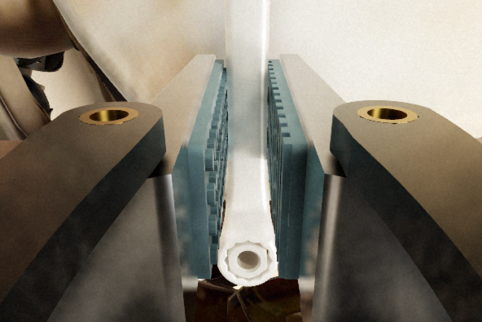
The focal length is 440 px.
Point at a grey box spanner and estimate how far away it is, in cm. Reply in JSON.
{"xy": [241, 258], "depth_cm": 13.9}
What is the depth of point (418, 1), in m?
0.11
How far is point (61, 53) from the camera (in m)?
0.76
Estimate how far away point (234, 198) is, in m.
0.11
